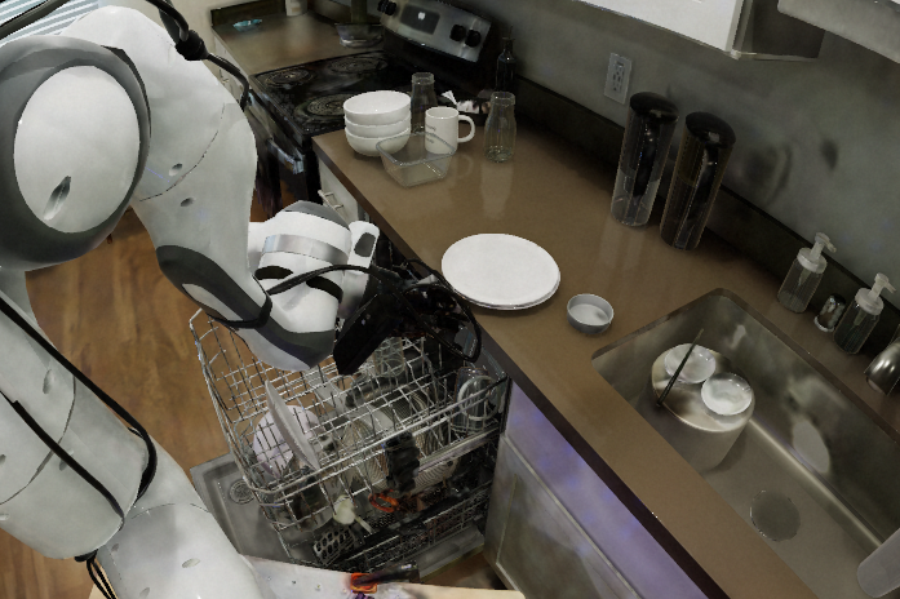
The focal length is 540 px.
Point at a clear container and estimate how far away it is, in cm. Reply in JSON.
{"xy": [422, 152], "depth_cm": 123.4}
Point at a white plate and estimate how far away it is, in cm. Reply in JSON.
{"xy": [524, 265], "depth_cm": 94.3}
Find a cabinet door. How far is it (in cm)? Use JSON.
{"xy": [549, 577], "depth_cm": 103.0}
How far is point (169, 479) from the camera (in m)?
0.364
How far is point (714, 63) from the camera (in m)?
0.959
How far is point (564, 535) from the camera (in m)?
0.892
